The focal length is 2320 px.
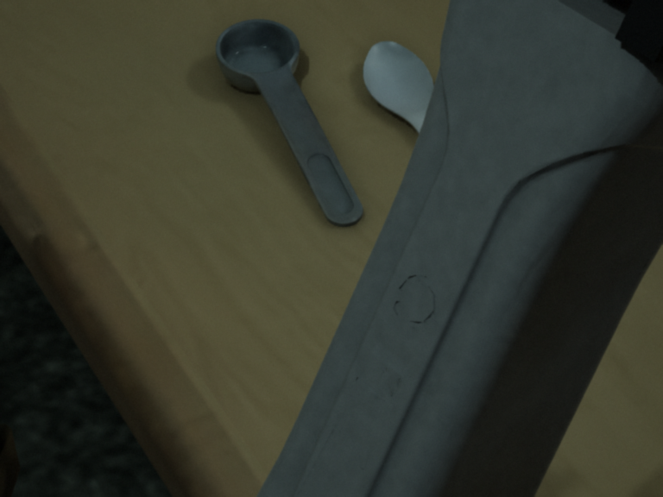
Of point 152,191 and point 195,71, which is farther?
point 195,71

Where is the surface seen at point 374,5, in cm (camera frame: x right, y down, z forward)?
(2.3, -12.8, 122.8)

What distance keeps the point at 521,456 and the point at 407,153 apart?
0.574 m

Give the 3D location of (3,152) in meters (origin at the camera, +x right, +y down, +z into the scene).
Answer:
(-0.160, -0.047, 1.138)

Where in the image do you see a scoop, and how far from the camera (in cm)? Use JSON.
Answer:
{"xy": [268, 42], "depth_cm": 118.9}

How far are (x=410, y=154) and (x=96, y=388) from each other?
0.419 meters

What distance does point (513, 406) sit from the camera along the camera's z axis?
1.810ft

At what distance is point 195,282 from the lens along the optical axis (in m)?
1.063

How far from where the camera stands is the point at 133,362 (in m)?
1.025

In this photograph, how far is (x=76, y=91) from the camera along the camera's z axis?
1175mm

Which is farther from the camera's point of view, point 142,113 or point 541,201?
point 142,113

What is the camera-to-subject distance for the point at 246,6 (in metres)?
1.229

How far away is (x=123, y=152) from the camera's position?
3.728 ft

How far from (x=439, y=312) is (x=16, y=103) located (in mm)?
660

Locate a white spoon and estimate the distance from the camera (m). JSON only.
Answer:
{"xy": [393, 66], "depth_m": 1.177}

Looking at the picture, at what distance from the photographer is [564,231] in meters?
0.526

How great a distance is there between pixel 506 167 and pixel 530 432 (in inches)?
2.85

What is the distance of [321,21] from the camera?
1.218m

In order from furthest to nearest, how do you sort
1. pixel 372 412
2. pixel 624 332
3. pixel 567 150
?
pixel 624 332
pixel 372 412
pixel 567 150
